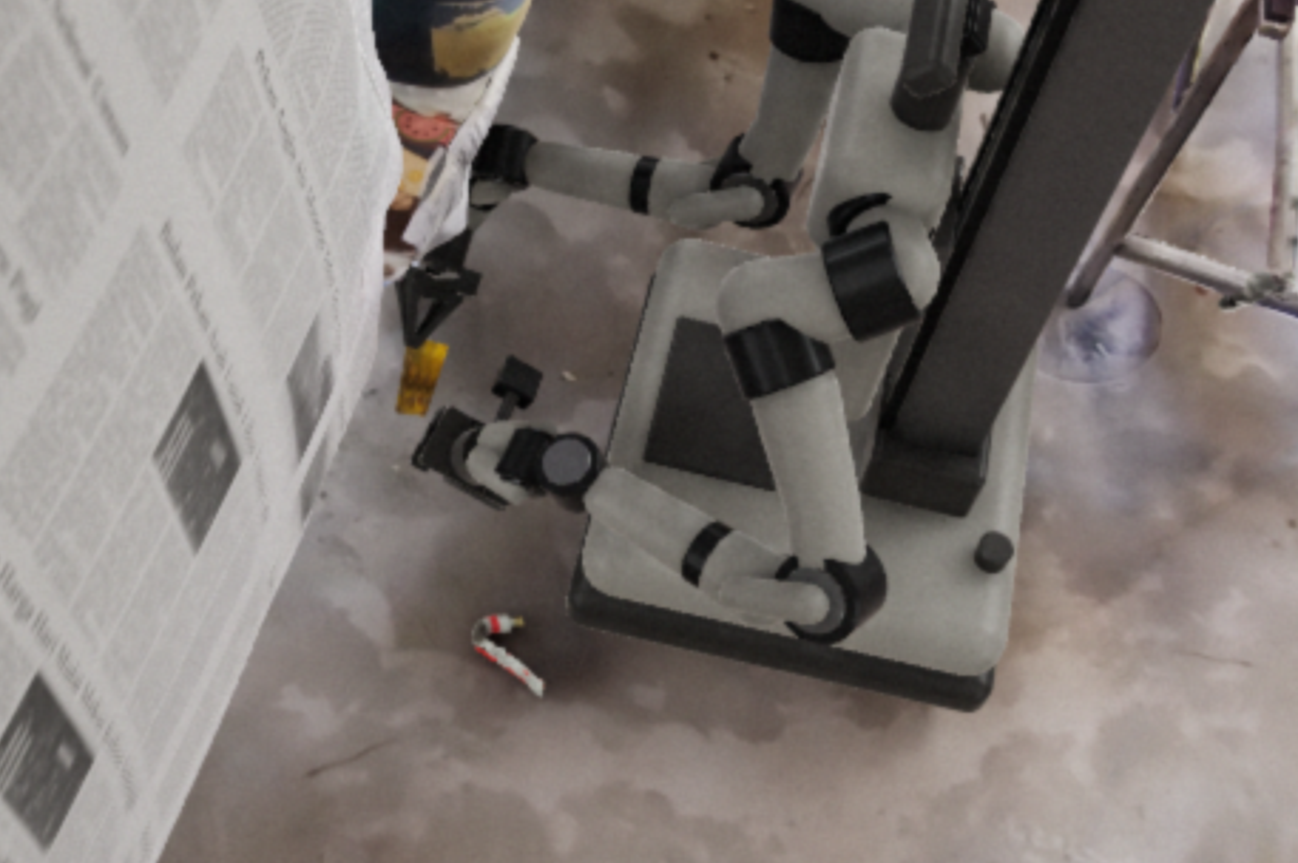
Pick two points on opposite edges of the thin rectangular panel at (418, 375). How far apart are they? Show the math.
True size ≈ 8.6 cm
Opposite edges: (407, 414), (429, 341)
Apparent size = sqrt((429 - 407)^2 + (414 - 341)^2) = 76 px
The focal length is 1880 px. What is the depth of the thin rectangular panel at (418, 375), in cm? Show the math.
Depth = focal length * true size / apparent size = 1880 * 8.6 / 76 = 212.7 cm
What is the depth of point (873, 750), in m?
2.149
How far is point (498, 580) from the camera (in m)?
2.158
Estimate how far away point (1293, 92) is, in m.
2.684
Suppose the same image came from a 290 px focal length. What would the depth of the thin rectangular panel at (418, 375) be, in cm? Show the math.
Depth = focal length * true size / apparent size = 290 * 8.6 / 76 = 32.8 cm
